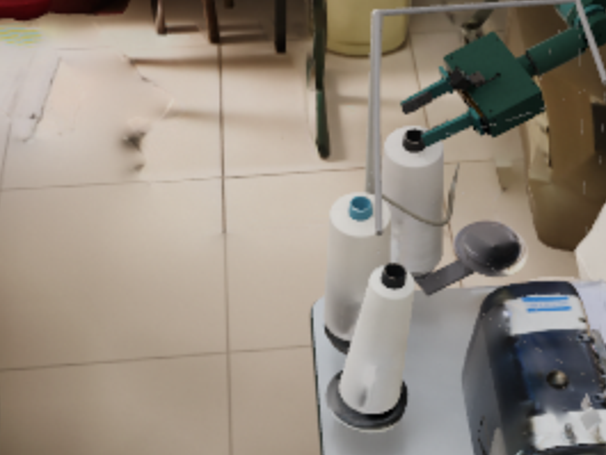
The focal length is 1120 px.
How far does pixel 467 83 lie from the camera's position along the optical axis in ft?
5.208

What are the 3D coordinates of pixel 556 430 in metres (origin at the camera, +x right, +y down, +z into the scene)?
(0.336, 0.270, 1.468)

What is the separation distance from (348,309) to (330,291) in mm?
38

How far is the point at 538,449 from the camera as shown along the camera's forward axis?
57.47 inches

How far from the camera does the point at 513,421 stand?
1512 millimetres

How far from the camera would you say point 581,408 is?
4.892 ft

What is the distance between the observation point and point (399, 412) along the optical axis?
165.4 cm

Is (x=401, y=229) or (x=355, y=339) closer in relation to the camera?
(x=355, y=339)

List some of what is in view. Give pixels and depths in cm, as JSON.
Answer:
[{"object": "grey thread cone stand", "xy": [376, 122], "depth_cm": 127.2}]

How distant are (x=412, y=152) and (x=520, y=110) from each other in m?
0.170

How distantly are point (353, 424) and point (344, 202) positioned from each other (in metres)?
0.326

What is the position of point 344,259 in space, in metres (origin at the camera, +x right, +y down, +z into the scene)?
(0.058, 0.045, 1.588)

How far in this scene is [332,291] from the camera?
1657 millimetres

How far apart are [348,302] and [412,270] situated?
174 mm

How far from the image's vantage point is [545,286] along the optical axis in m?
1.640

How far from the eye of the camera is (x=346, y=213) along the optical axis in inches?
61.85
